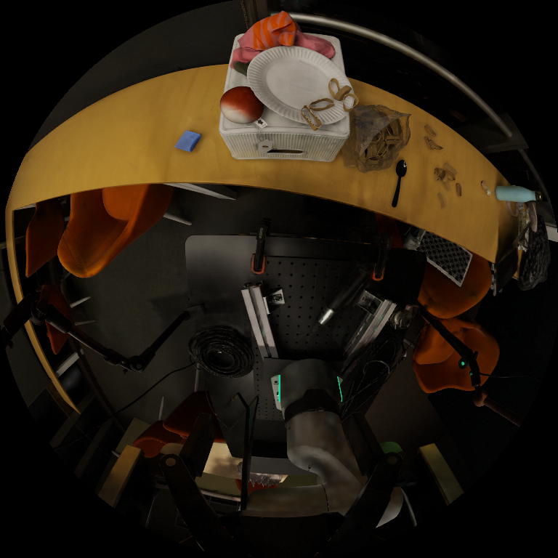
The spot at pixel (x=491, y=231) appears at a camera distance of 19 in.
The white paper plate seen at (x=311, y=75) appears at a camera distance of 10 in.
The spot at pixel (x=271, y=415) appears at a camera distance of 23 in.
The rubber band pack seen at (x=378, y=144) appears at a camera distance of 13 in.
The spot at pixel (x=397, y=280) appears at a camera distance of 17 in.
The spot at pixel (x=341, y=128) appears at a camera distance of 12 in.
